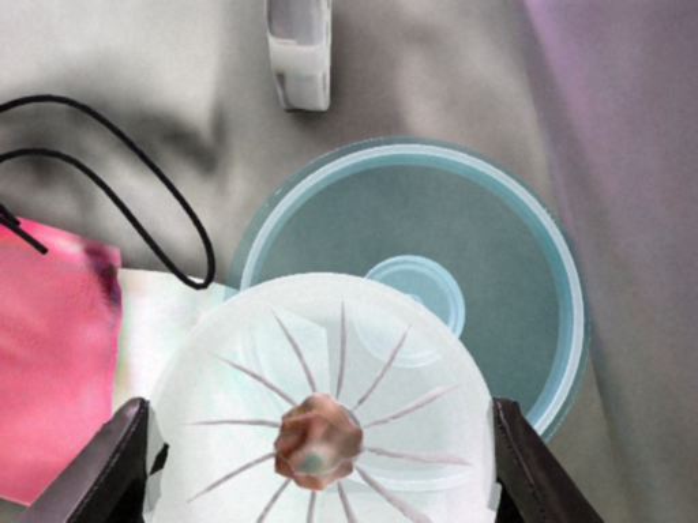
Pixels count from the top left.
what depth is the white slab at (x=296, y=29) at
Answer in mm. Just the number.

133

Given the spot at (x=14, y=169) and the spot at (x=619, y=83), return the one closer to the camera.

spot at (x=619, y=83)

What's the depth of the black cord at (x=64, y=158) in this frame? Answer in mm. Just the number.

176

